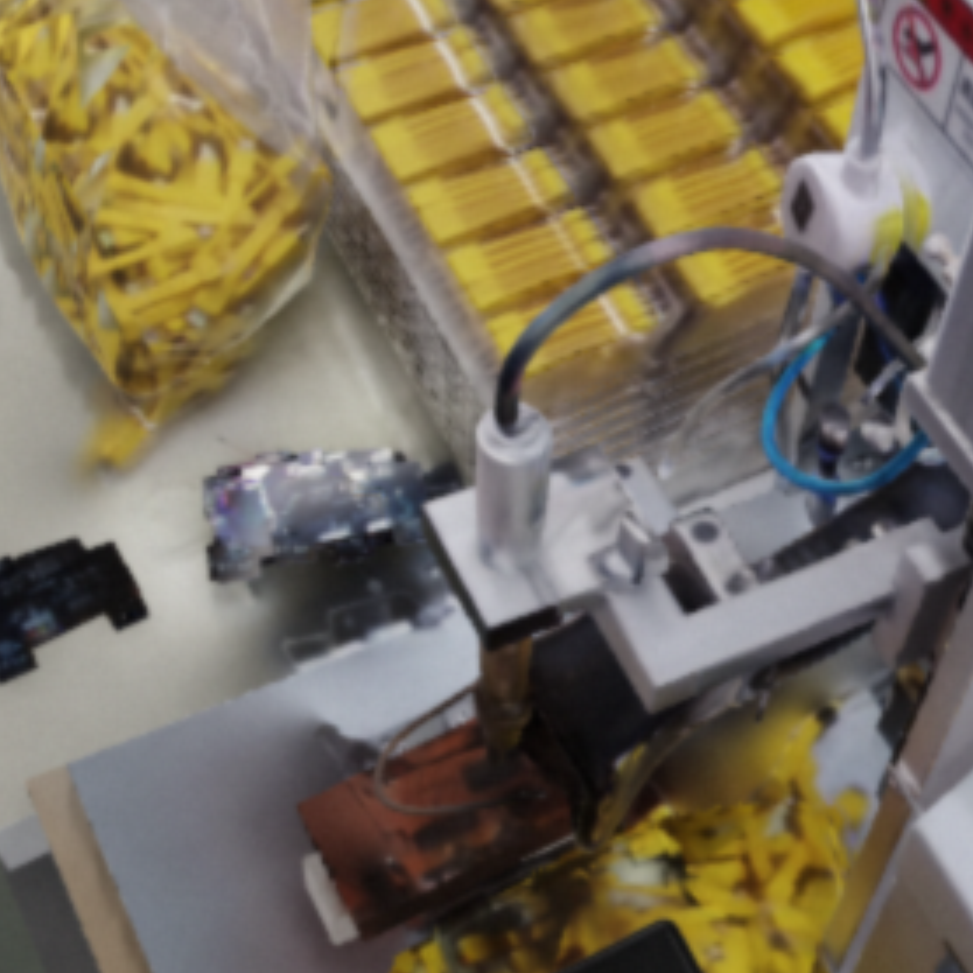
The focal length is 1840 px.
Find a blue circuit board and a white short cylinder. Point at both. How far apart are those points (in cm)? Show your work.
Blue circuit board: at (295, 488), depth ≈ 71.1 cm
White short cylinder: at (866, 208), depth ≈ 56.3 cm
Difference in the image plane ≈ 22.7 cm
Depth difference = 71.1 - 56.3 = 14.8 cm
Straight-line distance = √(difference in the image plane² + depth difference²) = √(22.7² + 14.8²) = 27.1 cm
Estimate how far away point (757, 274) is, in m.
0.709
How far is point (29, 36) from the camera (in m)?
0.758
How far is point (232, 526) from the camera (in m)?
0.704
